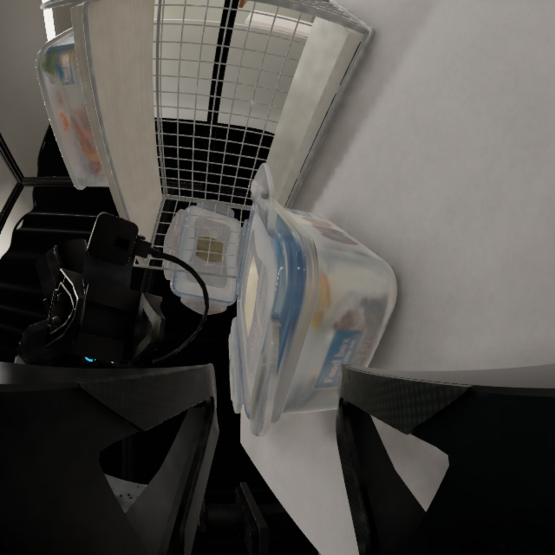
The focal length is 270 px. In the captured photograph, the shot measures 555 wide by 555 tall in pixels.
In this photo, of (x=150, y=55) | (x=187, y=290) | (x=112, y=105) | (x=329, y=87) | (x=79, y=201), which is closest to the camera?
(x=329, y=87)

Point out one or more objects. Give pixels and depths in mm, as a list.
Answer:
- small clear food container (334, 298): 91 mm

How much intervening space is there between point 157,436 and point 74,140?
1.25m

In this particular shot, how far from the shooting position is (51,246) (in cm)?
124.8

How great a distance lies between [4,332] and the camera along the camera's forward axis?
934 mm

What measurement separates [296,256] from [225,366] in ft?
4.16

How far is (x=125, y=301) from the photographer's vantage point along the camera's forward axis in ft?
0.72

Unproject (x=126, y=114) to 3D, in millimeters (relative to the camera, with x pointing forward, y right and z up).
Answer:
(219, -158, 170)

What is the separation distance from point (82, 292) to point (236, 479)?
1.29 m

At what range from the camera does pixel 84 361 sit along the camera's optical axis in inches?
32.86

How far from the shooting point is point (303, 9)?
0.347 ft

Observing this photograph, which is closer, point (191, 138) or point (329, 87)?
point (329, 87)

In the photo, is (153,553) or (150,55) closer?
(153,553)

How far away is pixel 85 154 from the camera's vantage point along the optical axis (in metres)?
0.22

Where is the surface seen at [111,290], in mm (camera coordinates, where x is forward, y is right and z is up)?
(211, -147, -12)

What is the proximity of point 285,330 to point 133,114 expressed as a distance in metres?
0.30

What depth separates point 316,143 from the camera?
204 millimetres

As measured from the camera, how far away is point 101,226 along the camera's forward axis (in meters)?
0.20
